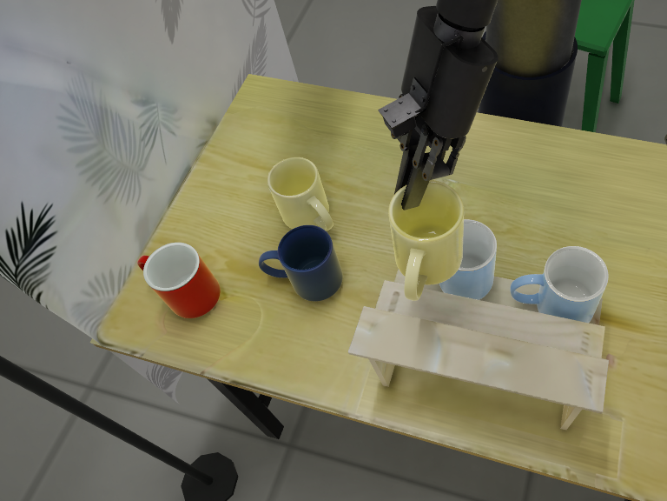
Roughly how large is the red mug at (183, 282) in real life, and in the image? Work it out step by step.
Actual span ≈ 12.0 cm
Edges: (158, 248), (205, 313)
Span in the image = √((205 − 158)² + (313 − 248)²) = 80 px
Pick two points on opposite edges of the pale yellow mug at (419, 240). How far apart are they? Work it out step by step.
Actual span ≈ 7.6 cm
Edges: (393, 245), (462, 234)
Span in the image = √((462 − 393)² + (245 − 234)²) = 70 px
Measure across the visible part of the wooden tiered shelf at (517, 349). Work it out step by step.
Actual span ≈ 29.5 cm
Edges: (359, 318), (607, 368)
Span in the image = √((607 − 359)² + (368 − 318)²) = 253 px
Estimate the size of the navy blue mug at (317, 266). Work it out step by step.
Actual span ≈ 11.7 cm
Edges: (280, 241), (341, 283)
Span in the image = √((341 − 280)² + (283 − 241)²) = 74 px
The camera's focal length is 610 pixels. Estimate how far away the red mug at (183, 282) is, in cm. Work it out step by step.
Distance from the camera = focal length × actual span ÷ span in the image = 610 × 12.0 ÷ 80 = 91.5 cm
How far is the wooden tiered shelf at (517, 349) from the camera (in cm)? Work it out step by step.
Distance from the camera = focal length × actual span ÷ span in the image = 610 × 29.5 ÷ 253 = 71.1 cm
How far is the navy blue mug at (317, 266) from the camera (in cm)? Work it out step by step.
Distance from the camera = focal length × actual span ÷ span in the image = 610 × 11.7 ÷ 74 = 96.4 cm
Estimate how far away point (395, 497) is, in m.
1.491
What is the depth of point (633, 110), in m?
2.085
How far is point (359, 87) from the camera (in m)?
2.217
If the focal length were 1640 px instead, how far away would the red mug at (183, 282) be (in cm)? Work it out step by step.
Distance from the camera = focal length × actual span ÷ span in the image = 1640 × 12.0 ÷ 80 = 246.0 cm
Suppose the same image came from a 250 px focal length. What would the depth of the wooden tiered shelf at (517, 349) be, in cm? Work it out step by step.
Distance from the camera = focal length × actual span ÷ span in the image = 250 × 29.5 ÷ 253 = 29.2 cm
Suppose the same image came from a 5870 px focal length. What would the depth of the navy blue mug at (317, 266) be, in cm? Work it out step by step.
Distance from the camera = focal length × actual span ÷ span in the image = 5870 × 11.7 ÷ 74 = 928.1 cm
